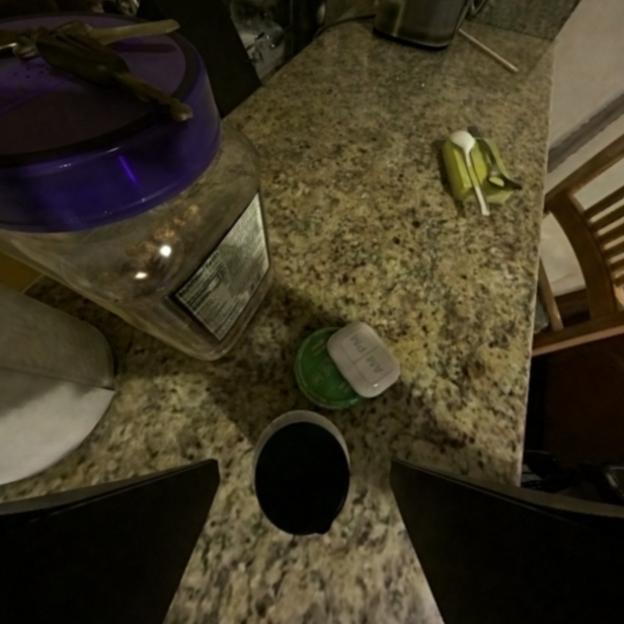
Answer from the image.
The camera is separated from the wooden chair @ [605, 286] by 598 millimeters.
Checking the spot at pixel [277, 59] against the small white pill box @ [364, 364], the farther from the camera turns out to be the spot at pixel [277, 59].
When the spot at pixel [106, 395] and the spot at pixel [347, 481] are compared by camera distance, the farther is the spot at pixel [106, 395].
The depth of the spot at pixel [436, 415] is 209 millimeters.
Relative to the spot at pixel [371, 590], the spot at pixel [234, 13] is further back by 446 millimeters.
